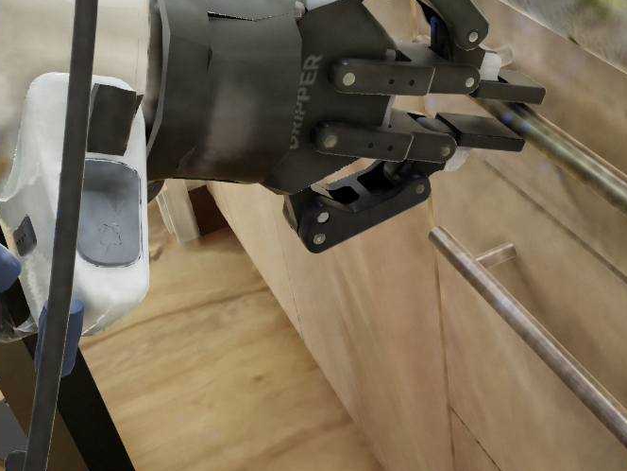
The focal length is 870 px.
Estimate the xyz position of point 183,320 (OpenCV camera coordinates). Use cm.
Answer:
(-21.1, 13.7, 140.7)

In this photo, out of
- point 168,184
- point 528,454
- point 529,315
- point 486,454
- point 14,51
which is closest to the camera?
point 14,51

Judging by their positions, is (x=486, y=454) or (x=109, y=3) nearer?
(x=109, y=3)

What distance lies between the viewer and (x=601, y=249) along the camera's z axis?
402 millimetres

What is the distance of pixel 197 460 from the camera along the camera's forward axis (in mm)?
1186

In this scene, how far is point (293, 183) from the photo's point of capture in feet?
1.097

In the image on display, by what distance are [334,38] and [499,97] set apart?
8.4cm

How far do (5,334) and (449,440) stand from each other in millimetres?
489

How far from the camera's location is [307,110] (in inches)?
12.55

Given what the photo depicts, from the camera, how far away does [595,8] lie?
28.7 cm

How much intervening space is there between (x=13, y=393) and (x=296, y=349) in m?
0.463

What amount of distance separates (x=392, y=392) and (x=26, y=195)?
2.100 ft

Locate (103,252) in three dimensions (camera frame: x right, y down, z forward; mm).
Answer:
(-59, 5, 241)

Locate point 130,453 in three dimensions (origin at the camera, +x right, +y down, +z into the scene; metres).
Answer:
(-0.256, 0.305, 1.213)

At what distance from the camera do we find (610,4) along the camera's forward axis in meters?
0.279

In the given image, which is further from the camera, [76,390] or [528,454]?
[76,390]

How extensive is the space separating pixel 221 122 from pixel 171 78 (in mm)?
23

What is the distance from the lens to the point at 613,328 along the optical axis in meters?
0.418

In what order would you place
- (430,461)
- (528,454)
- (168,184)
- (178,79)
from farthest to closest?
(168,184), (430,461), (528,454), (178,79)

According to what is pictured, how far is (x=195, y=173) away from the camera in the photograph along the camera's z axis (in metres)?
0.294

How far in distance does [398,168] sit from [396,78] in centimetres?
5.4

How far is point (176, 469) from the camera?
1180mm

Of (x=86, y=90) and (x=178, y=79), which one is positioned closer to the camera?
(x=86, y=90)
